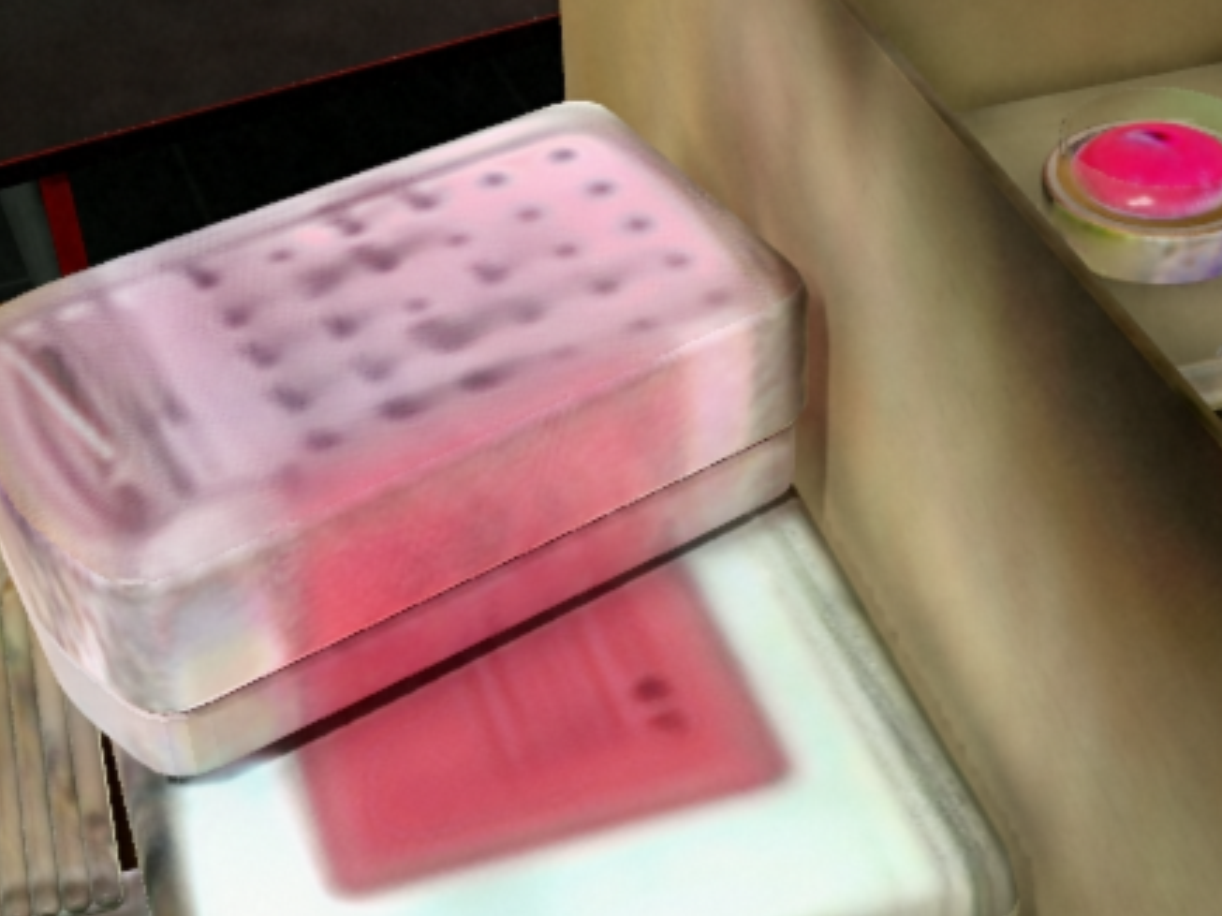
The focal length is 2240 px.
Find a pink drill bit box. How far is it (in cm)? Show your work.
Position in the image: (518, 296)
Endpoints: (14, 582), (752, 228)
Apparent size = √((752 − 14)² + (582 − 228)²) = 819 px
Real size ≈ 11.0 cm
Depth = focal length × real size / apparent size = 2240 × 11.0 / 819 = 30.1 cm
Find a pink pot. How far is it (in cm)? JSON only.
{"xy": [1170, 153], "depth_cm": 39.5}
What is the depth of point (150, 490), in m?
0.28
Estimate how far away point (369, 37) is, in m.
1.46
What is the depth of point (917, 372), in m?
0.27
